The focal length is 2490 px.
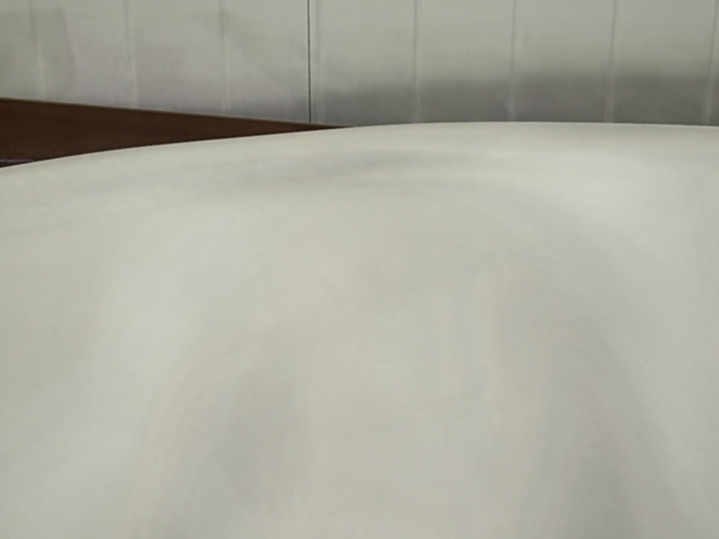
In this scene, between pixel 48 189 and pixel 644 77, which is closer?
pixel 48 189

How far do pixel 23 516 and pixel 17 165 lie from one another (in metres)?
0.140

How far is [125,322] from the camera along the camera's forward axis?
1003 mm

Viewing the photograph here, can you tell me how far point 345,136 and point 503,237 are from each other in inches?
2.99

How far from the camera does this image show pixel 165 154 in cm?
100.2

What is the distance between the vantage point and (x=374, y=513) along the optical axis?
95.6 centimetres

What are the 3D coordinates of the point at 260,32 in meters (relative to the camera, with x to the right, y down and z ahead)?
(-0.051, -0.124, 1.301)

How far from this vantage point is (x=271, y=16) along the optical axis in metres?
1.294

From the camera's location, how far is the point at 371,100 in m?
1.321

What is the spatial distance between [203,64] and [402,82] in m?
0.106

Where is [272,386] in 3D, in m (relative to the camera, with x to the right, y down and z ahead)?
(-0.034, 0.046, 0.986)

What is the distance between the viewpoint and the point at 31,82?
1342 mm

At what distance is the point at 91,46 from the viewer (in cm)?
132.1

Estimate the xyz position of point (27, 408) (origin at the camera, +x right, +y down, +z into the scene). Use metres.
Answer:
(-0.133, 0.055, 0.995)

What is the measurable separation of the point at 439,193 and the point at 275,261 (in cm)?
7.2

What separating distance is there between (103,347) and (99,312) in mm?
14

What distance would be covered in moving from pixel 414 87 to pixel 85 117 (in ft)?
0.580

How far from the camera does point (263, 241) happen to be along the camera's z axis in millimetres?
1008

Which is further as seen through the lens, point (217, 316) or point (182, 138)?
point (182, 138)

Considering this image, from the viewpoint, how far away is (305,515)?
3.141 feet
